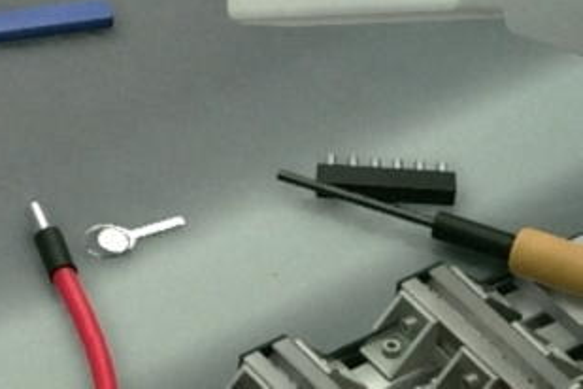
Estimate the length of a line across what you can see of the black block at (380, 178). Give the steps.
Physical size ≈ 7.5 cm
Edges: (317, 173), (456, 184)
Apparent size = sqrt((456 - 317)^2 + (184 - 173)^2) = 139 px
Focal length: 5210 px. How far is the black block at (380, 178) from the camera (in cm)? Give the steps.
Distance from the camera = focal length * physical size / apparent size = 5210 * 7.5 / 139 = 281.1 cm
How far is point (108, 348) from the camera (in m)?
2.714
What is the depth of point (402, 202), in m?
2.807
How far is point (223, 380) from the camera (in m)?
2.697
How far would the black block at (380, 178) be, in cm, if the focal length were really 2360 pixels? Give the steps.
Distance from the camera = focal length * physical size / apparent size = 2360 * 7.5 / 139 = 127.3 cm
